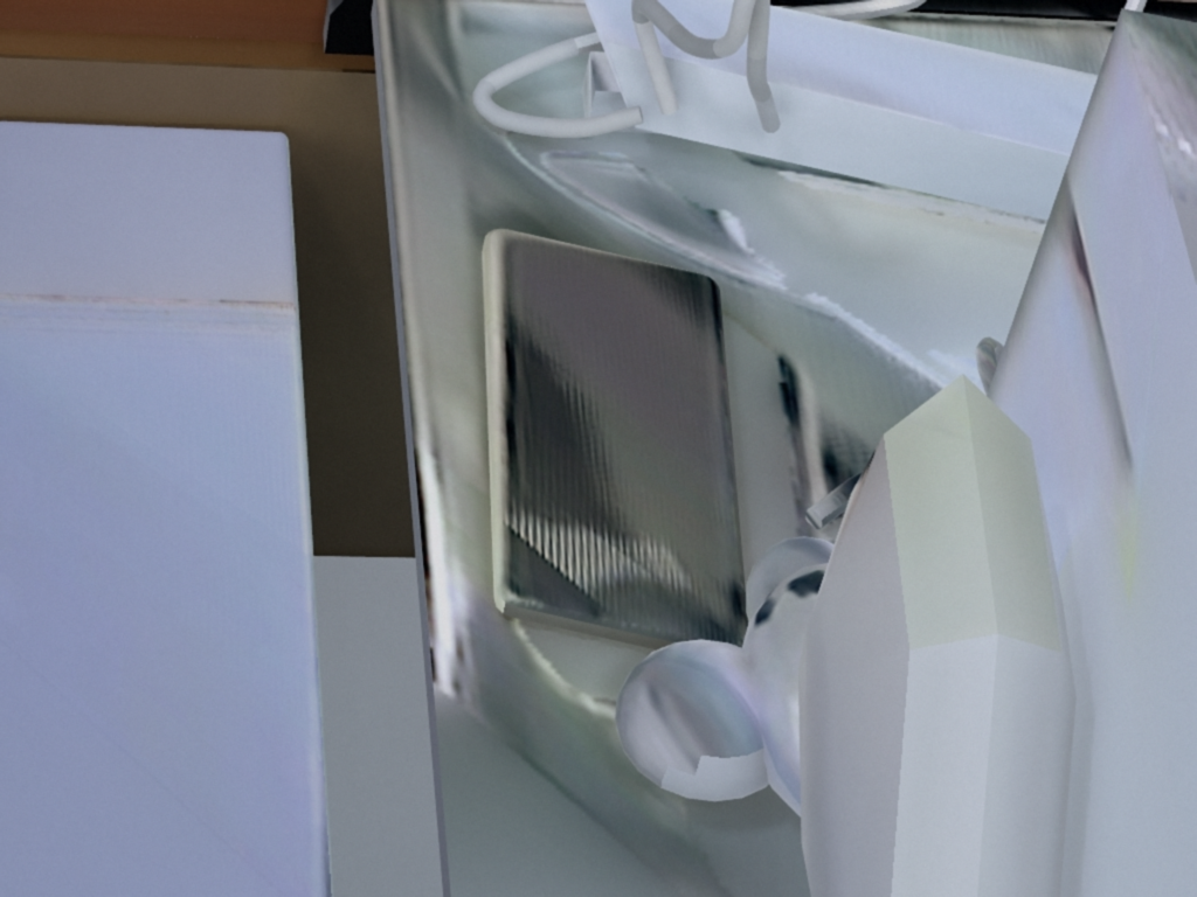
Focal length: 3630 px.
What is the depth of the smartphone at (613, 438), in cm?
125.5
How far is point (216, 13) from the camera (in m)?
1.379
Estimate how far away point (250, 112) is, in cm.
142.2
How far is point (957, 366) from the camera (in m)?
1.285
